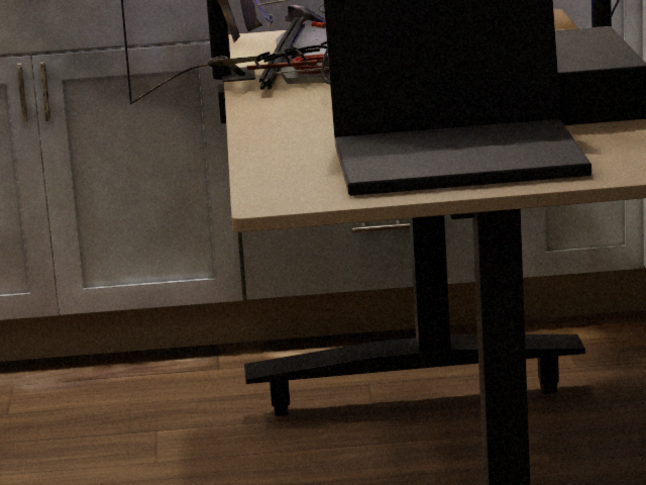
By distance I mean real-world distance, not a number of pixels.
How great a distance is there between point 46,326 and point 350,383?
0.722m

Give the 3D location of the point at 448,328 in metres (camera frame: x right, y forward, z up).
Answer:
(0.256, 4.180, -0.176)

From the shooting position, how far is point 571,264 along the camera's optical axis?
179.95 inches

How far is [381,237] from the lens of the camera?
451.8cm

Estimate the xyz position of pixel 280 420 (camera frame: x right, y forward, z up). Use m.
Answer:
(-0.089, 4.230, -0.368)

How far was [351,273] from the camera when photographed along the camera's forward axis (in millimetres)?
4540

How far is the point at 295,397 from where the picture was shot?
433.9 cm

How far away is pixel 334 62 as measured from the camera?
3.217 meters

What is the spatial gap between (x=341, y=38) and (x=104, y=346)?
161.1 cm

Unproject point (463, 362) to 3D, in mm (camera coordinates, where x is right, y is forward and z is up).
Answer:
(288, 4193, -245)

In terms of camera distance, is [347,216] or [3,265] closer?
[347,216]

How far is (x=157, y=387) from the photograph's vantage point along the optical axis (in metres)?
4.434

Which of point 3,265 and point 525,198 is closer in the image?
point 525,198

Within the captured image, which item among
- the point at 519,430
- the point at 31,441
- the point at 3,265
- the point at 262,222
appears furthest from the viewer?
the point at 3,265

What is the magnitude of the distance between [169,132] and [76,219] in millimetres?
282

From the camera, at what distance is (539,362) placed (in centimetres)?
424.8

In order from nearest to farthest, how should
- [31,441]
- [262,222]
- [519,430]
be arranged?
[262,222] < [519,430] < [31,441]

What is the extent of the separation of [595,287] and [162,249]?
99.2 cm

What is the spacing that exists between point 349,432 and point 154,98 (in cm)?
83.9

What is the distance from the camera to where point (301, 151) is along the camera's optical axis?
3.241 m

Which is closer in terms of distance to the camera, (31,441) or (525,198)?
(525,198)

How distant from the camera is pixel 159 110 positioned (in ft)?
14.414

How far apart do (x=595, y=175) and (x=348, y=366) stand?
126.0 centimetres
